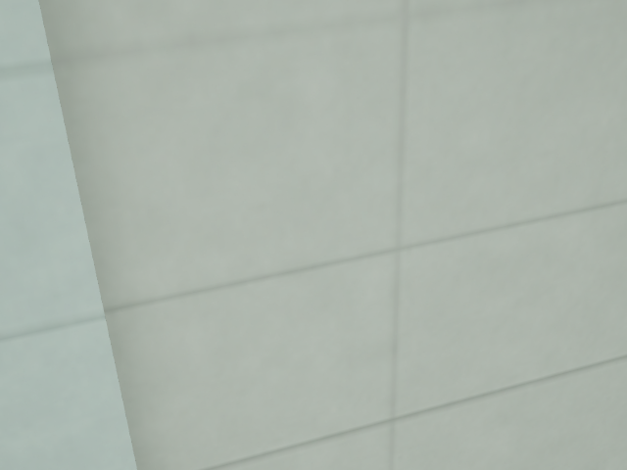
[request] Estimate the distance from the camera to the spot at pixel (490, 264). Use cm. Roughly is fine. Reply in plain English.
[reply] I'd say 107 cm.
[request] How far is the spot at pixel (73, 133) from where the picture was taken (cm)? Roughly is fine. Reply in plain English.
[reply] Approximately 80 cm.
[request] As seen in the photo, which lies farther from the camera: the spot at pixel (112, 8) or the spot at pixel (602, 316)? Reply in plain English.
[reply] Probably the spot at pixel (602, 316).
